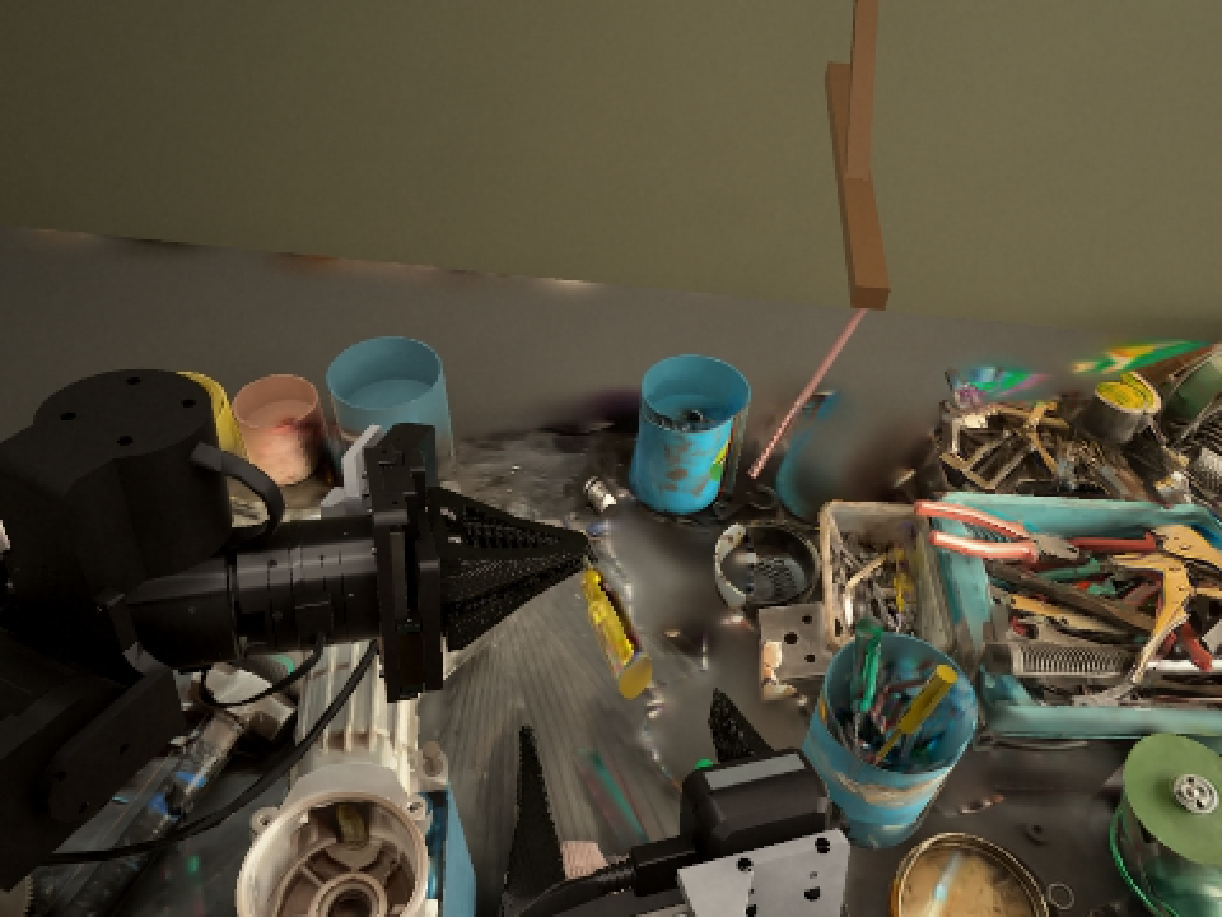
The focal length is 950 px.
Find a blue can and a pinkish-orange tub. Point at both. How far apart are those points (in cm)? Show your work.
Blue can: at (675, 464), depth: about 90.4 cm
Pinkish-orange tub: at (281, 403), depth: about 95.1 cm
Difference in the image plane: about 40.1 cm
Depth difference = 95.1 - 90.4 = 4.7 cm
Straight-line distance = sqrt(difference in the image plane^2 + depth difference^2) = sqrt(40.1^2 + 4.7^2) = 40.4 cm
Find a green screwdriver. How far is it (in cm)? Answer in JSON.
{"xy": [864, 643], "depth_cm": 67.6}
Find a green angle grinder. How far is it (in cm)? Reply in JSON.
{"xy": [1177, 803], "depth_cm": 68.1}
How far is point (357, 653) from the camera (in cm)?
54.0
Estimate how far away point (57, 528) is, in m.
0.318
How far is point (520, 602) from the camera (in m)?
0.438
